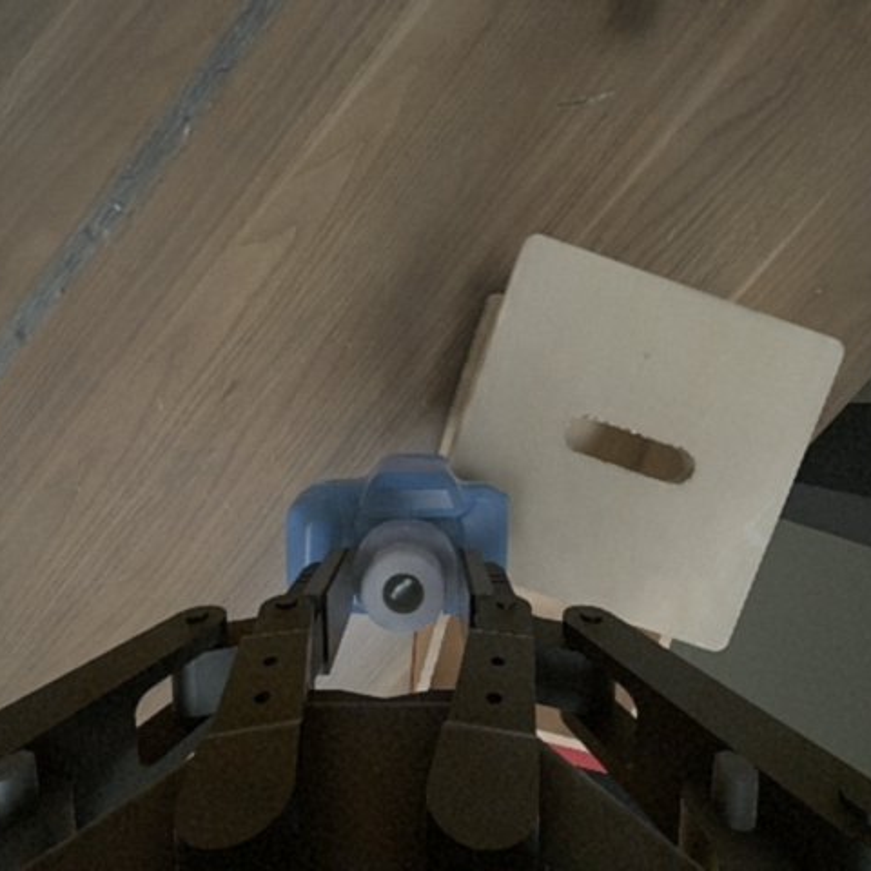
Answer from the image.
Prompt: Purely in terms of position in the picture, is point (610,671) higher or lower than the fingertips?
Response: lower

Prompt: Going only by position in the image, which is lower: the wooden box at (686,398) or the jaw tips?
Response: the jaw tips

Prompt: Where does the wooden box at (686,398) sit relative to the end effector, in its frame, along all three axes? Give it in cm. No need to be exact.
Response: 12 to the right / 6 up / 5 forward

